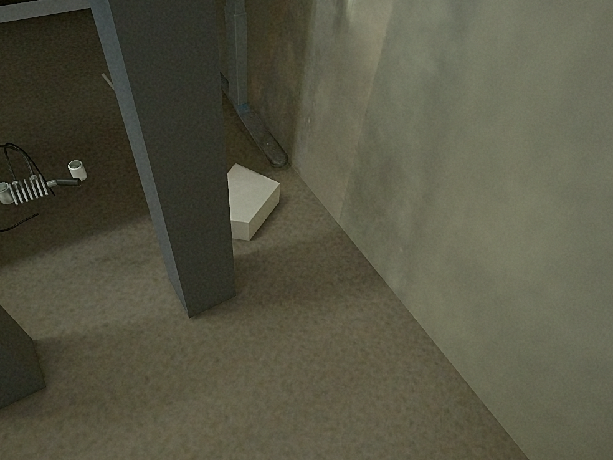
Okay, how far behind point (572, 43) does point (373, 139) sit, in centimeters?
About 48.3cm
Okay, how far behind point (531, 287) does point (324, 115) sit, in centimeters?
About 42.9cm
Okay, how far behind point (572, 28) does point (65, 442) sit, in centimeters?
About 34.8cm
